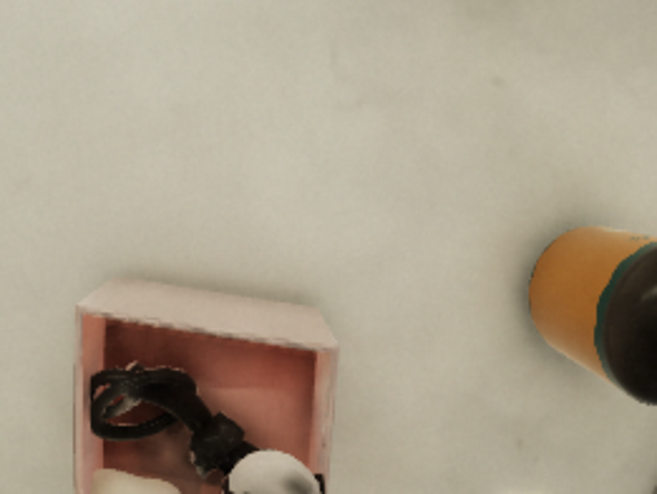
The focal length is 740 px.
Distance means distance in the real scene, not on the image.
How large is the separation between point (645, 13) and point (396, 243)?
5.18 inches

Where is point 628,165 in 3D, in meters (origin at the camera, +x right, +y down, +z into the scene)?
(0.113, -0.030, 0.263)

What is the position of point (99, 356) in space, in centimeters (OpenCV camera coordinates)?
(-6.9, 3.3, 21.5)

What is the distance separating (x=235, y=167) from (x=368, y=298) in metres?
0.065

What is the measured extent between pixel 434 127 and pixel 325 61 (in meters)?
0.044

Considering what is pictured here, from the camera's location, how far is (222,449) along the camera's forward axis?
0.214 meters

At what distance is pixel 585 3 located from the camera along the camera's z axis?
0.256 m

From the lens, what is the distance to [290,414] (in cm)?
22.6

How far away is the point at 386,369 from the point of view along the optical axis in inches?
10.36

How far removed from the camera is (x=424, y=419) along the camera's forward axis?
10.48 inches

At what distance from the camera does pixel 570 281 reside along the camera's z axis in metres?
0.223

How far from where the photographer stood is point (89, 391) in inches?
7.90

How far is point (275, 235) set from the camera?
0.838 feet

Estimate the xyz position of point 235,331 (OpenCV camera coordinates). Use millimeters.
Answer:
(-24, 22, 191)

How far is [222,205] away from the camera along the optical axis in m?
0.253
